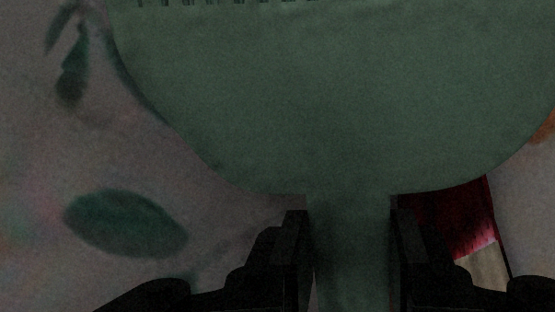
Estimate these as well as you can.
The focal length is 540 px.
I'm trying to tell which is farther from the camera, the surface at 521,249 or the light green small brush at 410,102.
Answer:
The surface at 521,249.
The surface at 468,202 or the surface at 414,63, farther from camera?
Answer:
The surface at 468,202.
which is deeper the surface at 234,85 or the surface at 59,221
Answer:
The surface at 59,221.
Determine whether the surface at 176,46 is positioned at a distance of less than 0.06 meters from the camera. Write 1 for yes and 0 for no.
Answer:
0
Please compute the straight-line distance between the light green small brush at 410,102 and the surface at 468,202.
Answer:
Approx. 0.069 meters.
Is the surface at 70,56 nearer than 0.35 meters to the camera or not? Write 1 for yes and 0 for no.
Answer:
1
